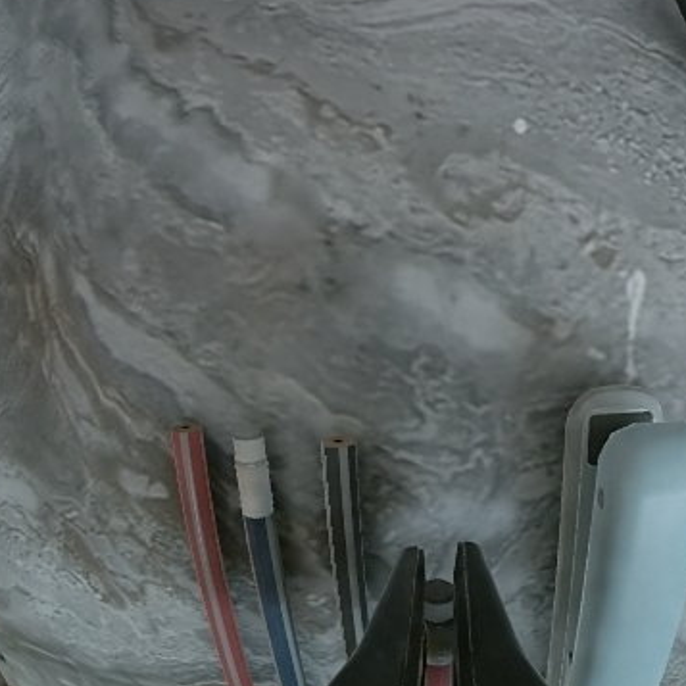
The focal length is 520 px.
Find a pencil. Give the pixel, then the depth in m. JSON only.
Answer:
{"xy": [348, 504], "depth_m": 0.114}

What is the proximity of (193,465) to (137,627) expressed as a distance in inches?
2.88

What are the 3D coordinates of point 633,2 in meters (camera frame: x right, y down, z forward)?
(0.063, -0.081, 0.090)

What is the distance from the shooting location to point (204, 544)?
12.3 centimetres

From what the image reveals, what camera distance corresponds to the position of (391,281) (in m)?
0.11

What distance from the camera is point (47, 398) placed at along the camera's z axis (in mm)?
136

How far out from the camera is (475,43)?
0.329ft

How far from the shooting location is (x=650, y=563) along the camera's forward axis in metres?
0.07

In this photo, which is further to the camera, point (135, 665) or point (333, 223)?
point (135, 665)

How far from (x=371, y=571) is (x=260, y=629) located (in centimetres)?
4.1

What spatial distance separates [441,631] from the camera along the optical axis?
91 mm

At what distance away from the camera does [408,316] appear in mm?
112

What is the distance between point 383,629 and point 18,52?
0.574ft

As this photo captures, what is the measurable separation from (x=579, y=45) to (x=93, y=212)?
125mm

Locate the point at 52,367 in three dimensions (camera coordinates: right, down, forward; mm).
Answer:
(-83, 7, 134)

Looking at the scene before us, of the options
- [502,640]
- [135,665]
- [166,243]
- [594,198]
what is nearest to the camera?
[502,640]

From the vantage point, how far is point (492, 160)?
104mm

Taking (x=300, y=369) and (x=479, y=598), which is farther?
(x=300, y=369)
